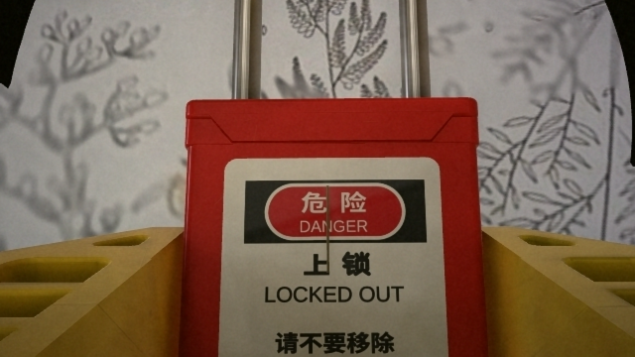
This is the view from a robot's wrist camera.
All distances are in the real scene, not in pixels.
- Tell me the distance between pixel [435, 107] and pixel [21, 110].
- Close to 0.135m.
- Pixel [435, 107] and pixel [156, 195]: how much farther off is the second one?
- Looks like 0.078m.
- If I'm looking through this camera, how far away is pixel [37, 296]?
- About 0.066m from the camera.
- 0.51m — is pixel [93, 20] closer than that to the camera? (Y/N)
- Y
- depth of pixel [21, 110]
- It's 0.191m away.
